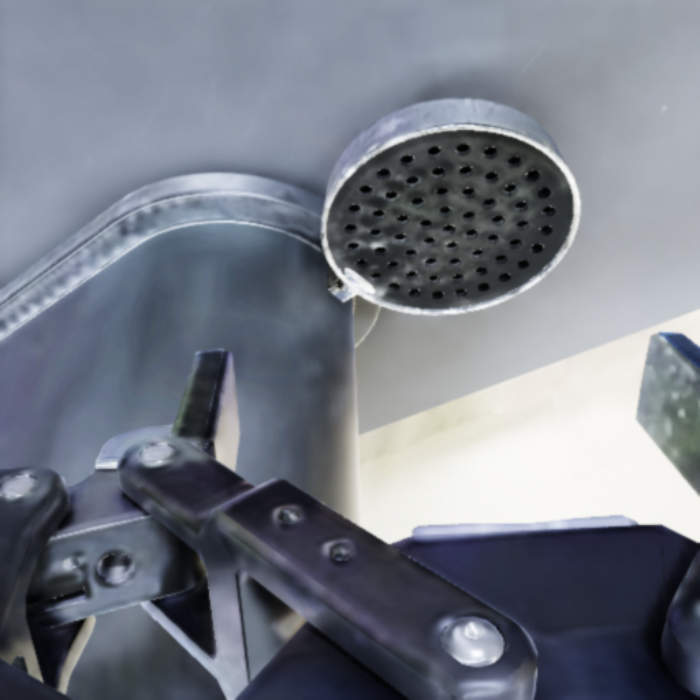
The distance between the lens and the black round drip tray at pixel (425, 209) is 26.1 centimeters.
Going straight from the point at (99, 595) to the black round drip tray at pixel (425, 209) covers 18.3 centimeters.
Looking through the camera, the point at (636, 502) is about 43.7 centimeters away.
